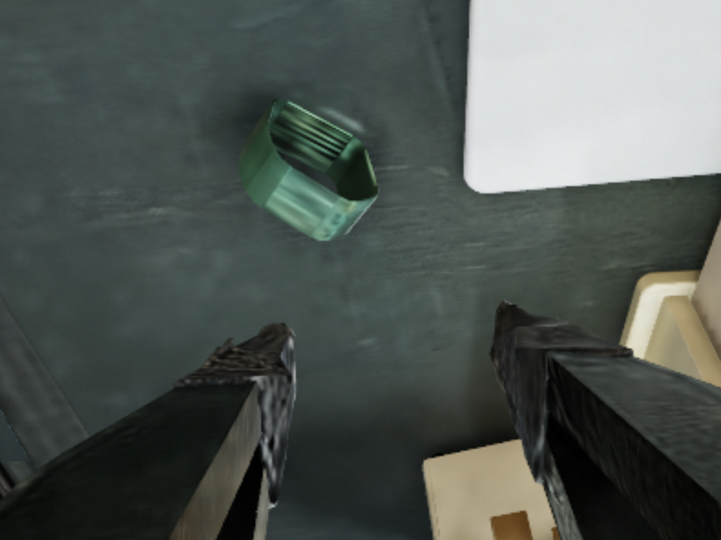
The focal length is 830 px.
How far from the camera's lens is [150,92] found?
0.273m

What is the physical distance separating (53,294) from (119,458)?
261 millimetres

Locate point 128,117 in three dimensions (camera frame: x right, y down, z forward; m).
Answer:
(-0.079, -0.052, 0.279)

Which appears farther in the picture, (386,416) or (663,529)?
(386,416)

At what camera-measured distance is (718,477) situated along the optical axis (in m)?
0.078

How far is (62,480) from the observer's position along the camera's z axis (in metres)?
0.086

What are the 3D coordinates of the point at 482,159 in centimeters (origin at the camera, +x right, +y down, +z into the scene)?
(4.3, -3.9, 29.2)

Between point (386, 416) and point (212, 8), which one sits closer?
point (212, 8)

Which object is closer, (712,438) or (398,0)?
(712,438)

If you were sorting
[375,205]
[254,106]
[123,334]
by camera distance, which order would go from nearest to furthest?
1. [254,106]
2. [375,205]
3. [123,334]

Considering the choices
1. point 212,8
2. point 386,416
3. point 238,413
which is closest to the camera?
point 238,413

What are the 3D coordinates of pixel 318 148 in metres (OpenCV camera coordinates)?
(-0.015, -0.043, 0.290)

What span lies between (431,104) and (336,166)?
0.131ft

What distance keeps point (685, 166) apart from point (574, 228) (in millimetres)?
47

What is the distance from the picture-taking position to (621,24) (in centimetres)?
26.0

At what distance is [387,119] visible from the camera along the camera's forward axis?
11.25 inches

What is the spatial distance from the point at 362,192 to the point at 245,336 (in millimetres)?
105

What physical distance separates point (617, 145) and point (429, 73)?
0.238ft

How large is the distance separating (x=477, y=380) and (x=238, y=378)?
0.281m

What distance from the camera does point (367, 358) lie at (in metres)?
0.370

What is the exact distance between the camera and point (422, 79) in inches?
10.86

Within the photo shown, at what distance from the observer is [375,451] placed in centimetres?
41.9

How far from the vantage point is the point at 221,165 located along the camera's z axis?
0.967ft
